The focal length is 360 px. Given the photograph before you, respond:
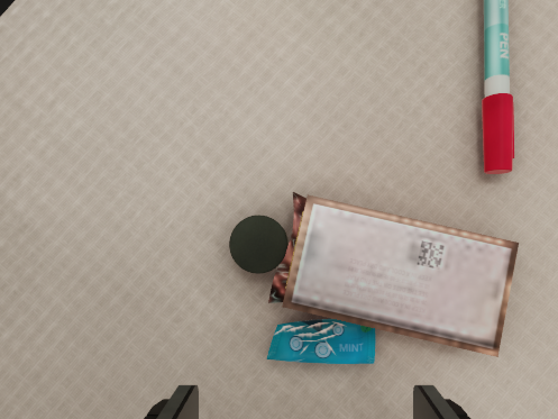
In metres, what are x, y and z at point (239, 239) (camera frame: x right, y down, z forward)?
(-0.020, 0.016, 0.188)

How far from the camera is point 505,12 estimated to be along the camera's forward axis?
20.1cm

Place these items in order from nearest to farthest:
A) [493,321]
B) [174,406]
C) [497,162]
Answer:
[174,406]
[493,321]
[497,162]

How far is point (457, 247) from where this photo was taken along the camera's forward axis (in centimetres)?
17.5

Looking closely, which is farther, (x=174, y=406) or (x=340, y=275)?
(x=340, y=275)

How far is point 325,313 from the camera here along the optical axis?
17.5 centimetres

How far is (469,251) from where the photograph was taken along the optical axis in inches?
6.87

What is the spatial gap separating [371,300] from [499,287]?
0.064 m

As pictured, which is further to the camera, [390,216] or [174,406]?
[390,216]

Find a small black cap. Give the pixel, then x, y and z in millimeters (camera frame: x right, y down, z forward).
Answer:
[267,244], at (-5, 19, 187)

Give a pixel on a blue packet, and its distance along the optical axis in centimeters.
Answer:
(292, 345), 19.6 centimeters

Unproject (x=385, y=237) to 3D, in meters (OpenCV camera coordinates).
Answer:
(0.054, 0.014, 0.177)

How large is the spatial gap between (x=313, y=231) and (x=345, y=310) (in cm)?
4.2

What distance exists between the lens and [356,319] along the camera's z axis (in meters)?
0.174

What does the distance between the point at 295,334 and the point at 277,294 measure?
2.9cm

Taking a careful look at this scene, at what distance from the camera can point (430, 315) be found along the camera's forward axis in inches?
6.80

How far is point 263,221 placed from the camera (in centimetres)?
18.8

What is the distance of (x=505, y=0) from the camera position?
20.2 centimetres

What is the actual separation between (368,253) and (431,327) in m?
0.048
